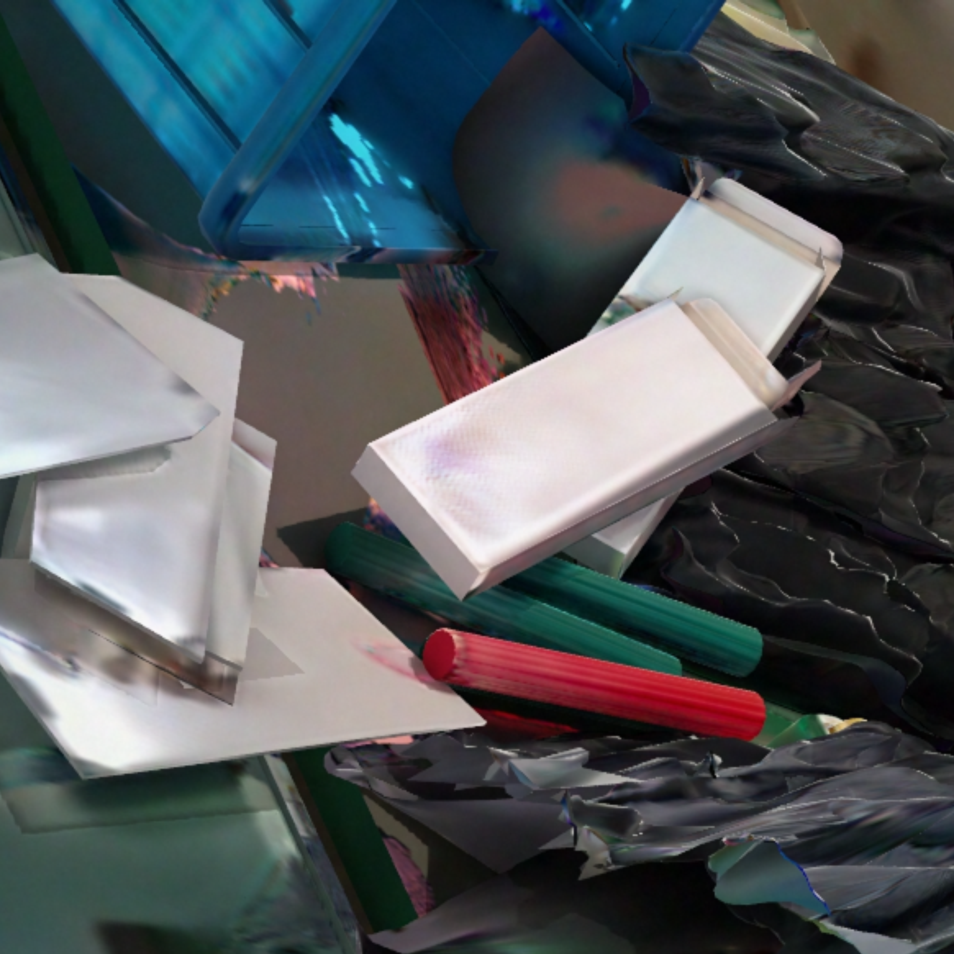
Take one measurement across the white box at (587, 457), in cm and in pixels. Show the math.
Real size ~ 13.4 cm
Edge pixels: (537, 361), (619, 519)
Size in pixels = sqrt((619 - 537)**2 + (519 - 361)**2) = 178 px
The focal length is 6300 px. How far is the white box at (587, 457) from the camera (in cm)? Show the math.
Distance from the camera = focal length * real size / size in pixels = 6300 * 13.4 / 178 = 474.3 cm
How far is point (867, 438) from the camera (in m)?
4.772
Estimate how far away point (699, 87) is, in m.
4.894
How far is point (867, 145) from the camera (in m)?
4.984
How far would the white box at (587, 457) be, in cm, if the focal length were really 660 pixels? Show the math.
Distance from the camera = focal length * real size / size in pixels = 660 * 13.4 / 178 = 49.7 cm
